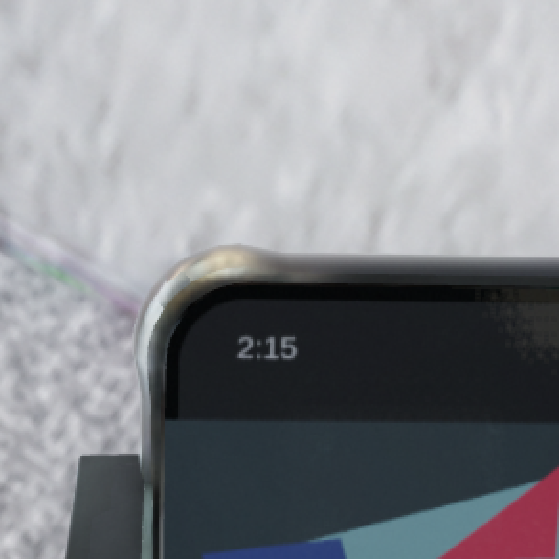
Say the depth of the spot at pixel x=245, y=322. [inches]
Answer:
5.8 inches, roughly.
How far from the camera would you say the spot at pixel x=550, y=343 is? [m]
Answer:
Roughly 0.150 metres from the viewpoint.
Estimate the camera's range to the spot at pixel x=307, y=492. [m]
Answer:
0.151 metres.
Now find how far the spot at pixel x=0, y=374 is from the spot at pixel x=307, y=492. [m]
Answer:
roughly 0.068 metres
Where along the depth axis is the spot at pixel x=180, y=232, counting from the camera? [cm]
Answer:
20.3 centimetres, roughly.
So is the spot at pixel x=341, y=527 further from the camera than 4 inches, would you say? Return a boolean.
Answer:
True
